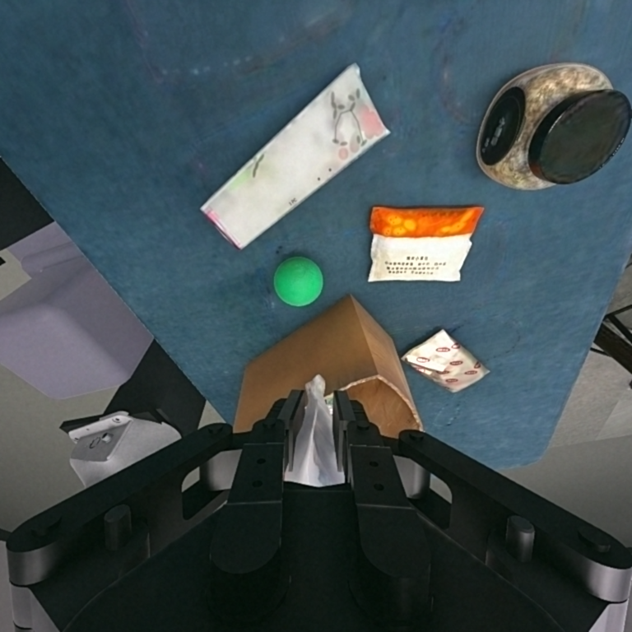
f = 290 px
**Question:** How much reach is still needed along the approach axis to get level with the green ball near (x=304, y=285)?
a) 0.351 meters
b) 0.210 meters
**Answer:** b

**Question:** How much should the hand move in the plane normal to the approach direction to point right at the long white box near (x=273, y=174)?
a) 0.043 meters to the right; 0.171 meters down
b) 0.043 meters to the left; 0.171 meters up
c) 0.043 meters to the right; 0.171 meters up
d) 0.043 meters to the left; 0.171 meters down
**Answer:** b

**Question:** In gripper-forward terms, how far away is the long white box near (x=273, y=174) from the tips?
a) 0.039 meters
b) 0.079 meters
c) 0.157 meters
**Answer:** c

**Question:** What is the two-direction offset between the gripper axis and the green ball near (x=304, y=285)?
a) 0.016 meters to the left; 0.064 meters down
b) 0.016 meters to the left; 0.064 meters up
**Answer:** b

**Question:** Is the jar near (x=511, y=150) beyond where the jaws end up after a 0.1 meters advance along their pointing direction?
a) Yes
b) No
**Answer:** a

